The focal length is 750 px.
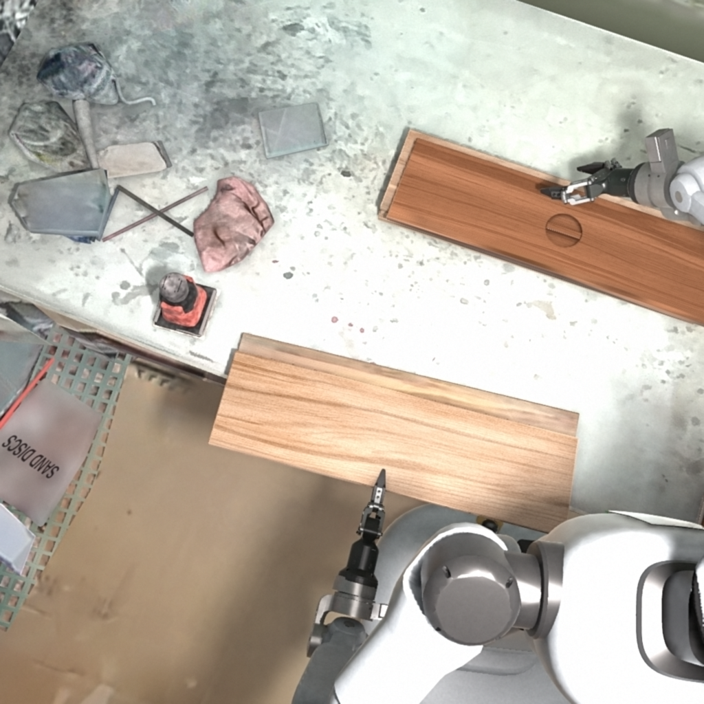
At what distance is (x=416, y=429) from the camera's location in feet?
4.432

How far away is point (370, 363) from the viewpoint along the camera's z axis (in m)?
1.411

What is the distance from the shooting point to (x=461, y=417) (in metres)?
1.361

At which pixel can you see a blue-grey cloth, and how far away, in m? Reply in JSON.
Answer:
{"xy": [89, 73], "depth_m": 1.535}

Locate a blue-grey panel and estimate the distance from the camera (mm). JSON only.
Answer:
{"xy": [82, 200], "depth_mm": 1447}

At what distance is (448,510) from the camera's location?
1.834 metres

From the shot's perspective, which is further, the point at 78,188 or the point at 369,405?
the point at 78,188

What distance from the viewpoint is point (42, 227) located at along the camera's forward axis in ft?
4.700

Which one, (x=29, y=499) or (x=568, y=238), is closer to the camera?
(x=568, y=238)

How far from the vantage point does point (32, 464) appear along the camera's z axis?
2.055 meters

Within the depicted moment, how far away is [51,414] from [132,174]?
883mm

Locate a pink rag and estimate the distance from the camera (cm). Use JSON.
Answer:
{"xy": [236, 202], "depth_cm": 147.4}

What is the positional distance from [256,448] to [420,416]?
0.986ft

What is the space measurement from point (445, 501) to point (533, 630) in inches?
20.69

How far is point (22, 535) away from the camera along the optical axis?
203.8 centimetres

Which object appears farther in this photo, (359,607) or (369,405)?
(369,405)

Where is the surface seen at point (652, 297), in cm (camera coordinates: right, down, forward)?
(56.1, -10.2, 139.3)

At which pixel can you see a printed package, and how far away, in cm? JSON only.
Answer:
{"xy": [62, 443], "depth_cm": 206.8}

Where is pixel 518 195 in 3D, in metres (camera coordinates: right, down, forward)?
(0.322, -0.302, 1.442)

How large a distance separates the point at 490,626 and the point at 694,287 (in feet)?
2.969

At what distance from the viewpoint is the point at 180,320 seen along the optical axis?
139.6cm
